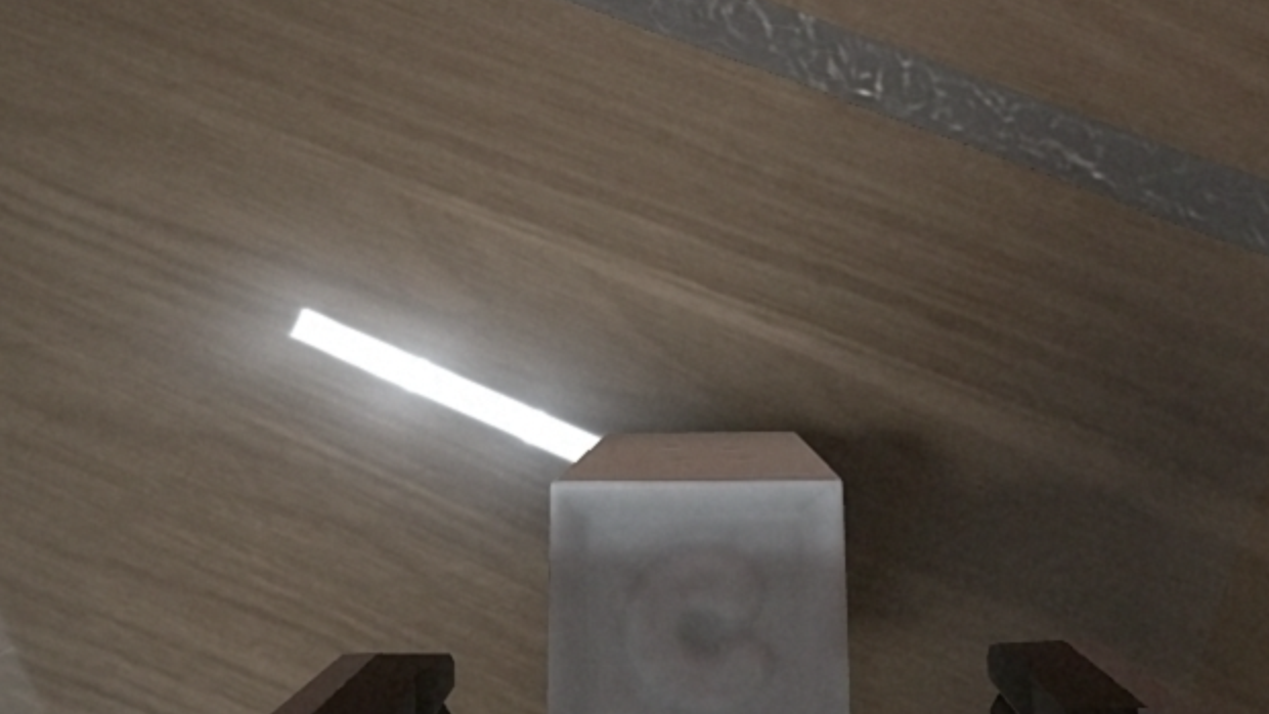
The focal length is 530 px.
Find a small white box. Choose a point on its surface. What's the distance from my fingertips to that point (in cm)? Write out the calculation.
Where the fingertips would meet: pixel (721, 690), depth ~ 7.9 cm
Small white box: pixel (651, 606), depth ~ 9.0 cm
Ahead = object depth - fingertip depth = 9.0 - 7.9 = 1.1 cm
Right of the fingertips ~ -1.2 cm
Down from the fingertips ~ -0.6 cm
Distance = sqrt(ahead**2 + right**2 + down**2) = sqrt(1.1**2 + (-1.2)**2 + (-0.6)**2) = 1.7 cm
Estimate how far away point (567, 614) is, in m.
0.091
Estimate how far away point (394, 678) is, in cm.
6.9
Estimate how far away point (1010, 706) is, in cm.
7.5
